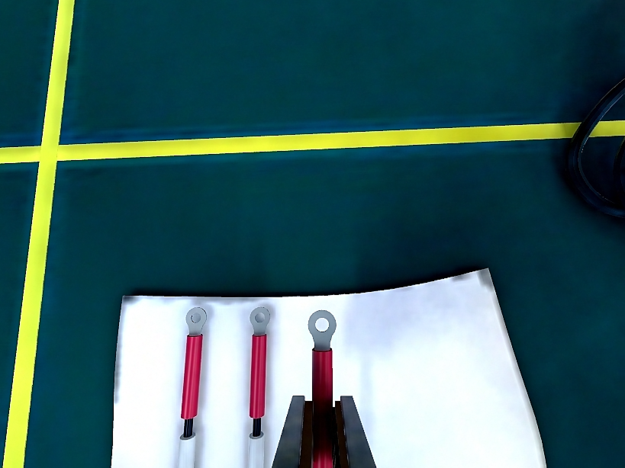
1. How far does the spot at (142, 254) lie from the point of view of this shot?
It's 161 mm away.
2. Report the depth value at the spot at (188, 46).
It's 182 mm away.
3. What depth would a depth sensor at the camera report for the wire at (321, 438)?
It's 93 mm away.
